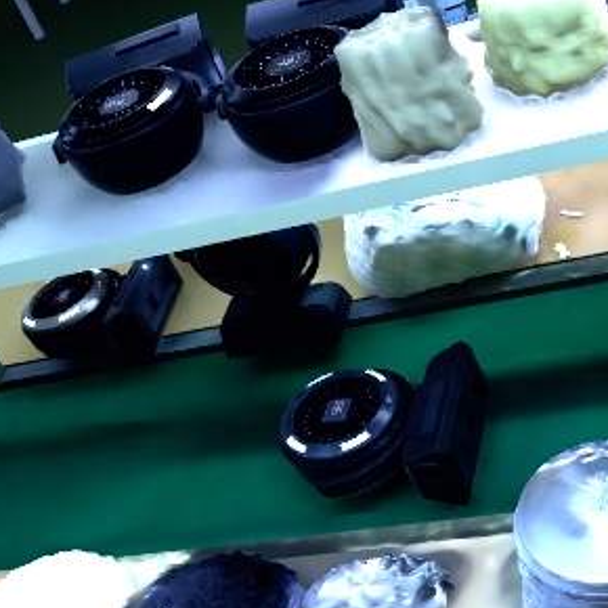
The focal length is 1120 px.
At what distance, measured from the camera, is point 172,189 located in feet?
4.460

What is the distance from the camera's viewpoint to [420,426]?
144.6cm

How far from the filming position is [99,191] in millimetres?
1429

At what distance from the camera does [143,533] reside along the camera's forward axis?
1.623 m

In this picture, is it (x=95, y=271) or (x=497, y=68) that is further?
(x=95, y=271)

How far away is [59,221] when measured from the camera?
1405 mm

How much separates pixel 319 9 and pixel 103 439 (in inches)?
32.19

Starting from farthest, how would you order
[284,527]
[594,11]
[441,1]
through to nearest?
[441,1], [284,527], [594,11]

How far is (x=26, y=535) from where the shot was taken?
1.713 metres

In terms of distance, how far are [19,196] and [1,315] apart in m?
0.808

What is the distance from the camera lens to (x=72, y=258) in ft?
4.412

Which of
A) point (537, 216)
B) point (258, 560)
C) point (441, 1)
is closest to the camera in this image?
point (258, 560)

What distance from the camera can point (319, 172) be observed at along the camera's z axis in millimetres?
1260

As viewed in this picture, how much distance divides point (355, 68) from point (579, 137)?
0.238 m

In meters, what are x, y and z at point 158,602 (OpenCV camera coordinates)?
(-0.182, 0.372, 1.409)

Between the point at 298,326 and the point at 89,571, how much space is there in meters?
0.485

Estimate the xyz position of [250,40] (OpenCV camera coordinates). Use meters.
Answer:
(-0.067, -0.332, 1.401)

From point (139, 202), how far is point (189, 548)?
1.662ft

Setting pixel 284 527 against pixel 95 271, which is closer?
pixel 284 527

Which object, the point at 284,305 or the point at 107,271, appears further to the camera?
the point at 107,271

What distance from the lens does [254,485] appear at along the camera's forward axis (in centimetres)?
161.6

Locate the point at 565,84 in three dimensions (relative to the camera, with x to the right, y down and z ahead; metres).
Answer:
(0.277, -0.232, 1.183)

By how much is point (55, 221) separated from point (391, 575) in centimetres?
60.0
